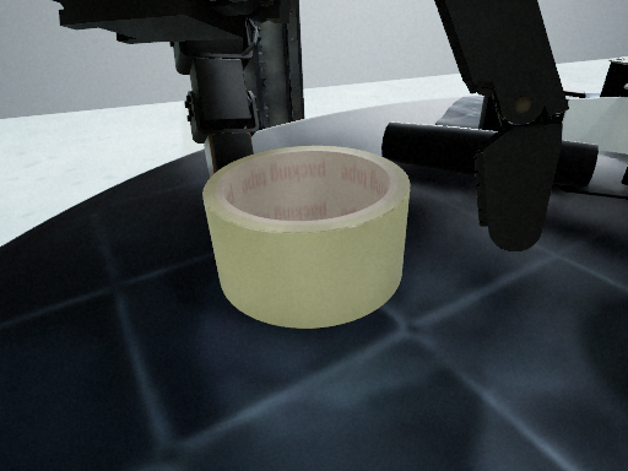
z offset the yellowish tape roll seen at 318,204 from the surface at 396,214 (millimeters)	73
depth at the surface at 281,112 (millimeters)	785
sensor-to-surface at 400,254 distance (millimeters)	183
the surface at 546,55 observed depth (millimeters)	96
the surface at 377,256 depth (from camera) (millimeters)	165
